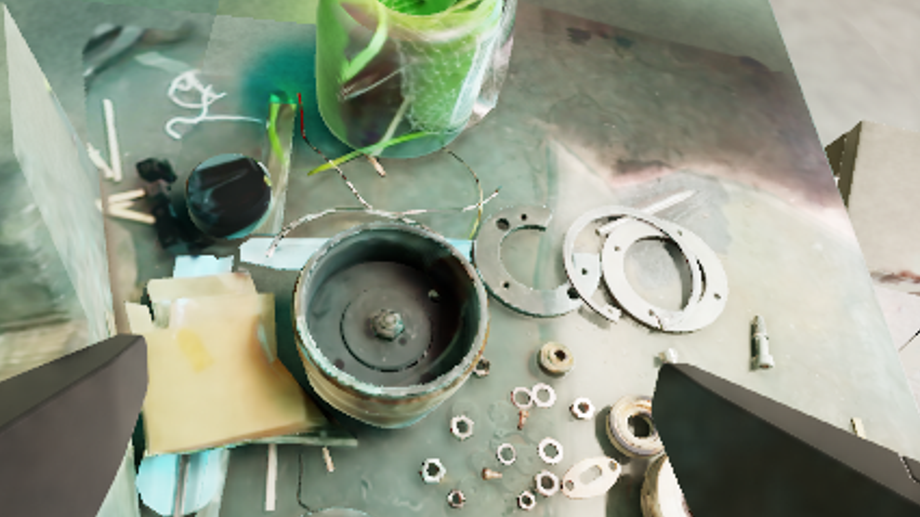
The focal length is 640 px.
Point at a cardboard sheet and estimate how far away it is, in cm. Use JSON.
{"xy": [215, 405], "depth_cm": 31.9}
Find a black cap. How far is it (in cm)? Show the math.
Pixel: (243, 200)
Edges: (184, 195), (272, 195)
Size in the image = 272 - 184 = 88 px
Physical size ≈ 5.3 cm
Depth = focal length × physical size / size in the image = 640 × 5.3 / 88 = 38.5 cm
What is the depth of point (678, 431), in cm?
10.1
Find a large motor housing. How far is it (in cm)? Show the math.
Pixel: (356, 316)
Edges: (316, 390), (457, 248)
Size in the image = √((457 - 316)² + (390 - 248)²) = 200 px
Physical size ≈ 10.3 cm
Depth = focal length × physical size / size in the image = 640 × 10.3 / 200 = 33.0 cm
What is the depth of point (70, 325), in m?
0.305
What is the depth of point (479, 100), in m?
0.475
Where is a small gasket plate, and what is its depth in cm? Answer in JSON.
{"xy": [598, 485], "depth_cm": 34.6}
